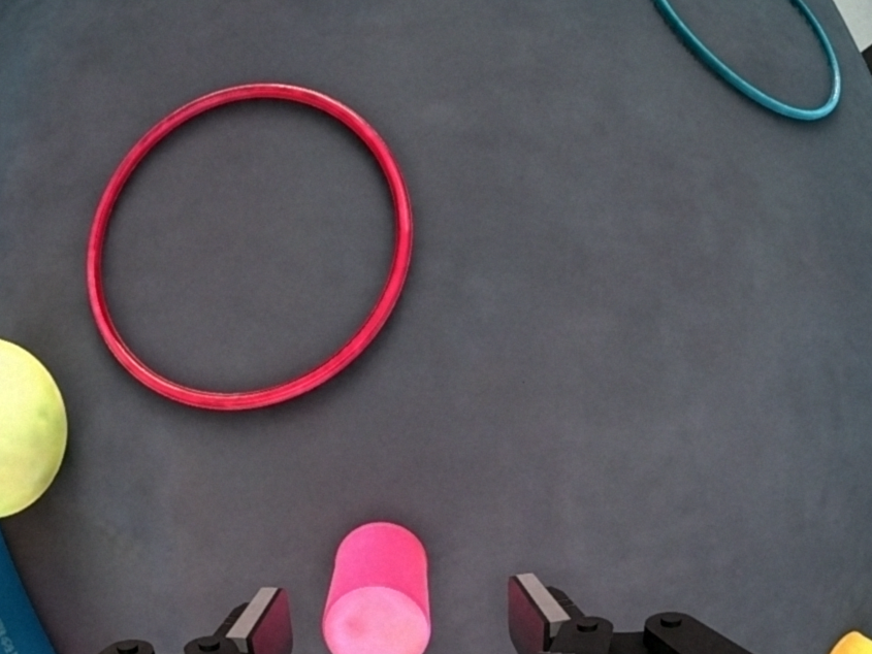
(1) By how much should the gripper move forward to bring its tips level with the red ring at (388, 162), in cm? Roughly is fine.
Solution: 3 cm.
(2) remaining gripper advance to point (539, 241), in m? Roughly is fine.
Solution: 0.03 m.
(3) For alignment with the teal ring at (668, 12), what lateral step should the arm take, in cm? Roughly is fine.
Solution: Right by 14 cm.
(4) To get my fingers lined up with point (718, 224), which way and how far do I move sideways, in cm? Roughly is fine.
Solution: Right by 14 cm.
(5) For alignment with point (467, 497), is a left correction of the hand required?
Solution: No.
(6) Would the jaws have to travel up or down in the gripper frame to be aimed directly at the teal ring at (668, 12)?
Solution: Up.
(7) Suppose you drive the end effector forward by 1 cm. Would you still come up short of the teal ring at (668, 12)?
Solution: Yes.
